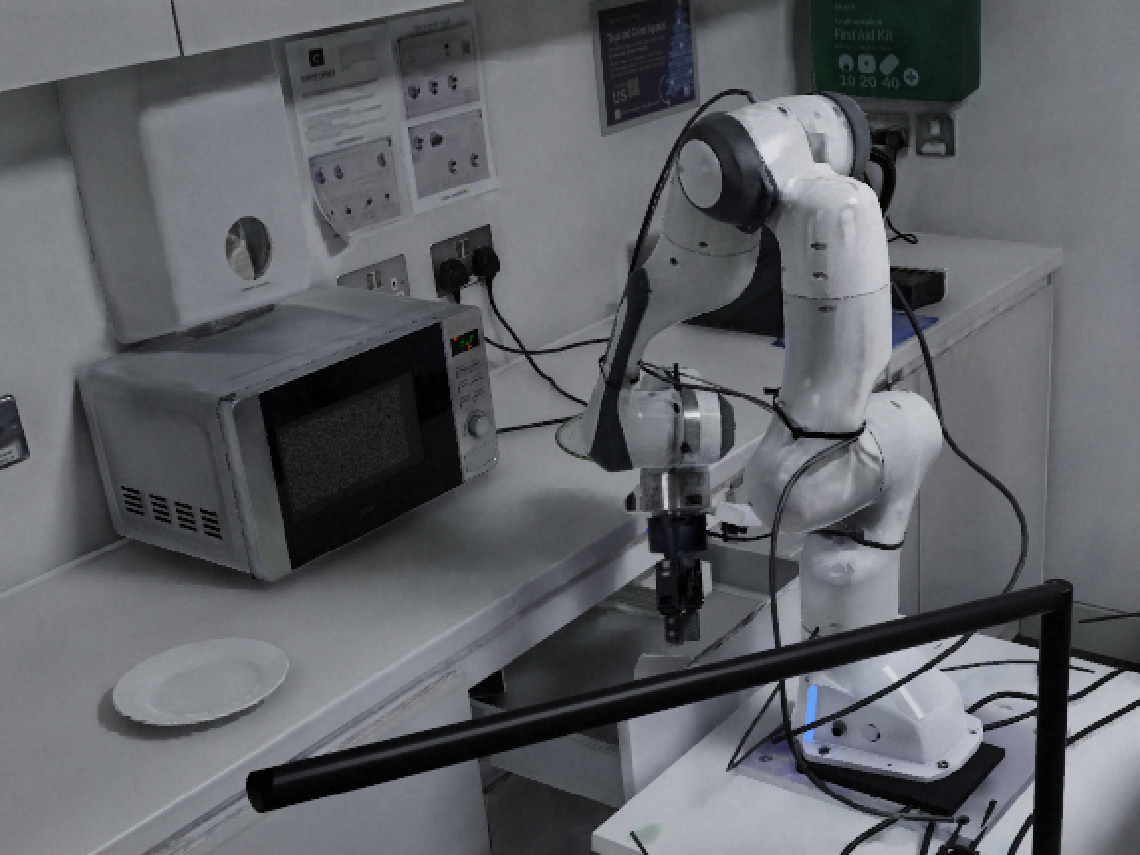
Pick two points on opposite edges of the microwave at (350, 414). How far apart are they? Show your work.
Actual size ≈ 53.4 cm
Opposite edges: (107, 498), (487, 367)
Size in pixels = sqrt((487 - 107)^2 + (498 - 367)^2) = 402 px
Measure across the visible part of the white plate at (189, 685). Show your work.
Actual size ≈ 18.7 cm
Opposite edges: (113, 703), (287, 659)
Size in pixels = sqrt((287 - 113)^2 + (703 - 659)^2) = 179 px
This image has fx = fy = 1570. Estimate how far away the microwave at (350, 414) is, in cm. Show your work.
Depth = focal length * actual size / size in pixels = 1570 * 53.4 / 402 = 208.6 cm
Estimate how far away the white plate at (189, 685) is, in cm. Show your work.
Depth = focal length * actual size / size in pixels = 1570 * 18.7 / 179 = 164.0 cm
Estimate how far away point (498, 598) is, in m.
1.91
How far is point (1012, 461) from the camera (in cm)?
319.5
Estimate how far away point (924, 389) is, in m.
2.79
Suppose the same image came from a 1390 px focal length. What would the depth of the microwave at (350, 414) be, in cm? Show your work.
Depth = focal length * actual size / size in pixels = 1390 * 53.4 / 402 = 184.6 cm
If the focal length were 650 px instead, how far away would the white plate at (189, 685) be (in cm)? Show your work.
Depth = focal length * actual size / size in pixels = 650 * 18.7 / 179 = 67.9 cm
